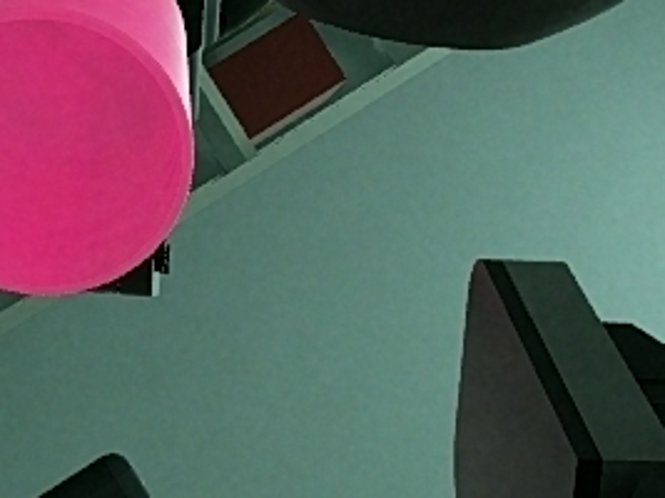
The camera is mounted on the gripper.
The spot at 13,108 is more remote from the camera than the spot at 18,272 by 30 mm.
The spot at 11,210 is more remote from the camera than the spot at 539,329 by 72 mm.
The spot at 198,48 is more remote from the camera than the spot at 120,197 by 64 mm.
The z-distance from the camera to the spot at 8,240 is 205 mm.
